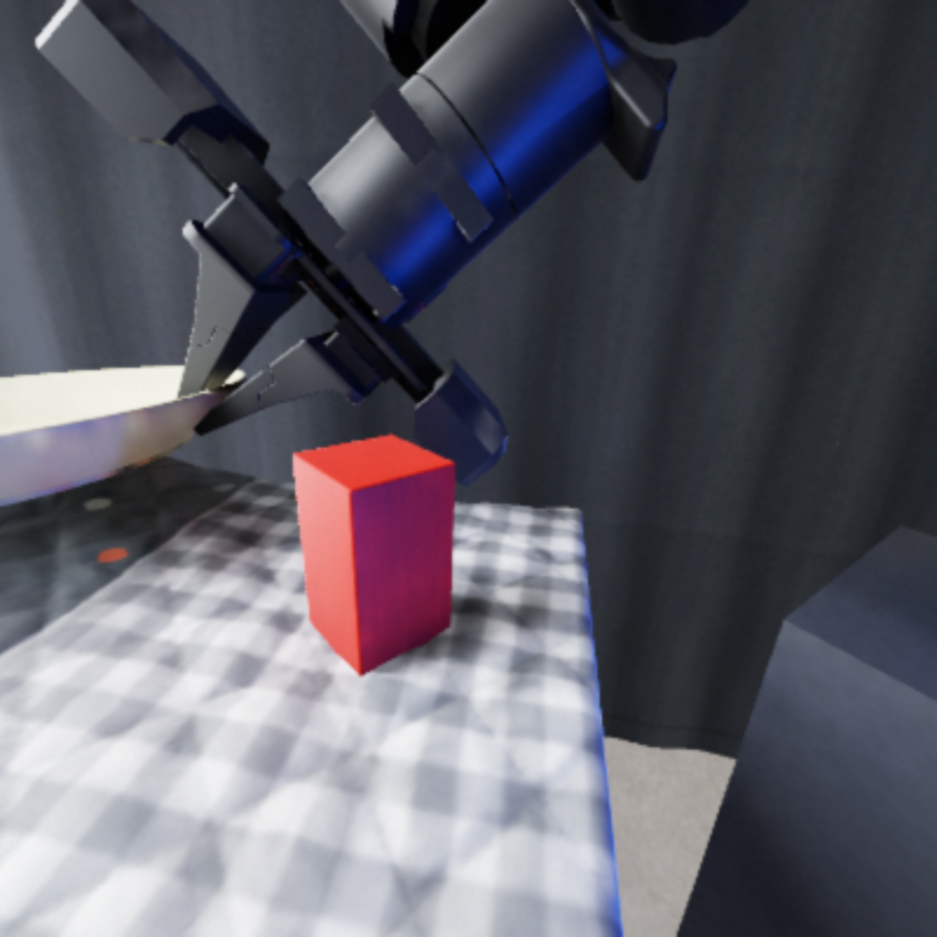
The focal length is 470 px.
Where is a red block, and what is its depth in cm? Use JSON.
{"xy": [368, 523], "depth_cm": 11.4}
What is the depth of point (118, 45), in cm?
13.2
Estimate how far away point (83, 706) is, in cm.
11.5
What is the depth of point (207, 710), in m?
0.116
